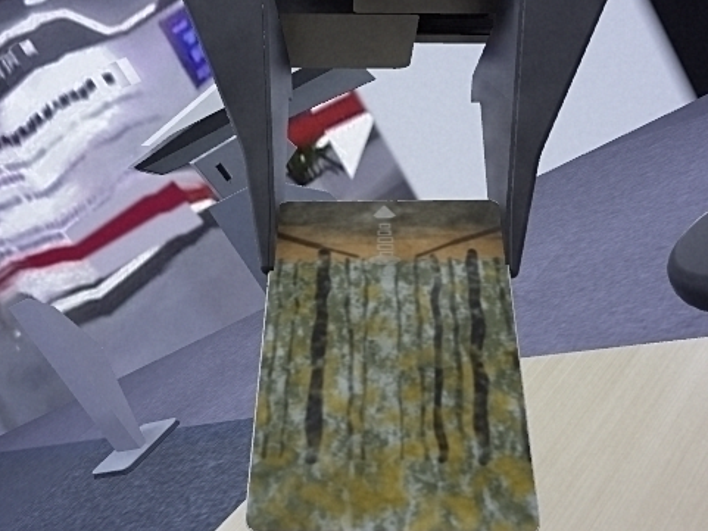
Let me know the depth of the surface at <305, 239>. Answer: The camera is 20.9 centimetres from the surface at <305, 239>.
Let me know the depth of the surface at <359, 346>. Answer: The camera is 18.9 centimetres from the surface at <359, 346>.
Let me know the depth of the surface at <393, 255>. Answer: The camera is 20.5 centimetres from the surface at <393, 255>.
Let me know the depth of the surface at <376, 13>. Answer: The camera is 26.0 centimetres from the surface at <376, 13>.
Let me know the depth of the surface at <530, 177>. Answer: The camera is 20.4 centimetres from the surface at <530, 177>.
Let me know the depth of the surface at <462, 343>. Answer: The camera is 18.9 centimetres from the surface at <462, 343>.
